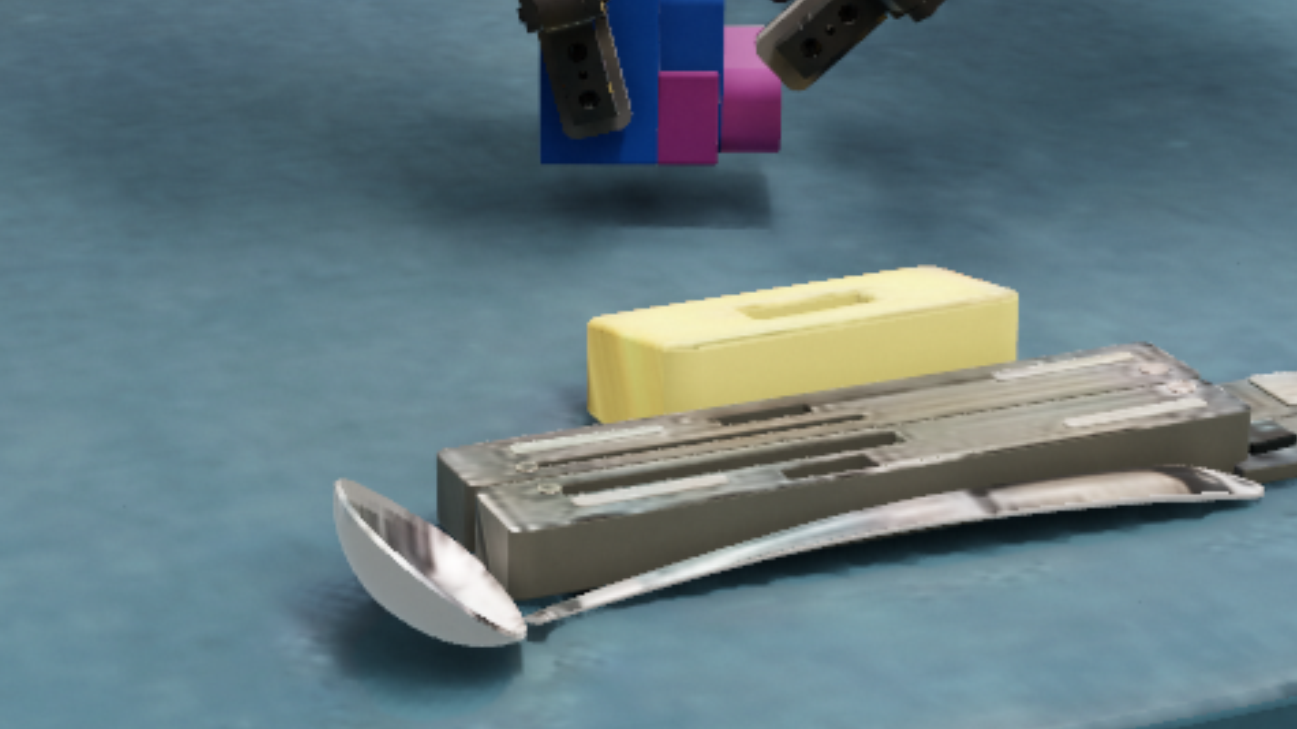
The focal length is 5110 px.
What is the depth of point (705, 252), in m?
1.596
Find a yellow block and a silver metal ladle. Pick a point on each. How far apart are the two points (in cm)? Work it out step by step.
Yellow block: pixel (793, 326), depth ~ 142.2 cm
Silver metal ladle: pixel (391, 536), depth ~ 134.0 cm
Offset across the image ~ 11.9 cm
Depth offset = 142.2 - 134.0 = 8.2 cm
Total distance = sqrt(offset across the image**2 + depth offset**2) = sqrt(11.9**2 + 8.2**2) = 14.5 cm
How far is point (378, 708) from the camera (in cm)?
127.5
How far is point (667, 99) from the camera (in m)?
1.601
